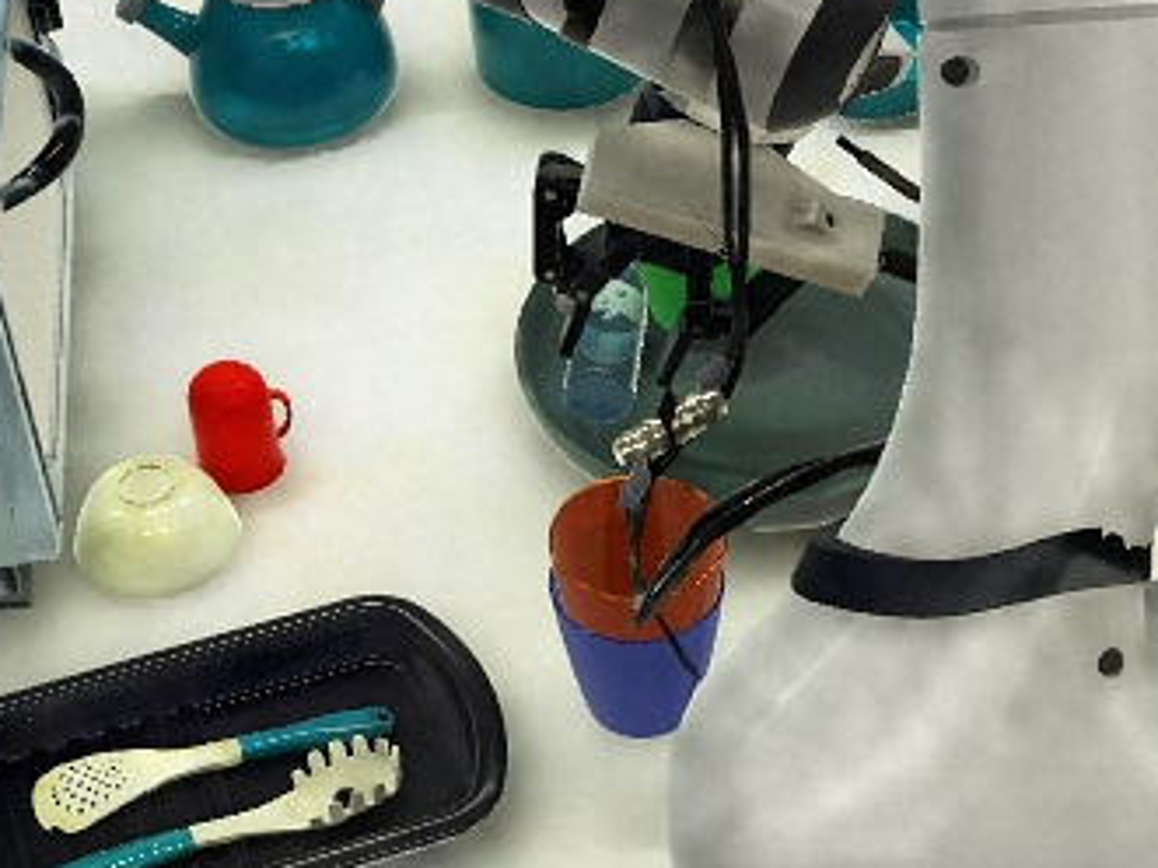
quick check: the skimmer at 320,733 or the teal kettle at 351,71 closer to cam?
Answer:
Pretty sure it's the skimmer.
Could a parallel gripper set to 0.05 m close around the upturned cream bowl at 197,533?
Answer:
No
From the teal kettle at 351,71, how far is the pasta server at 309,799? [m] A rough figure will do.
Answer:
About 0.5 m.
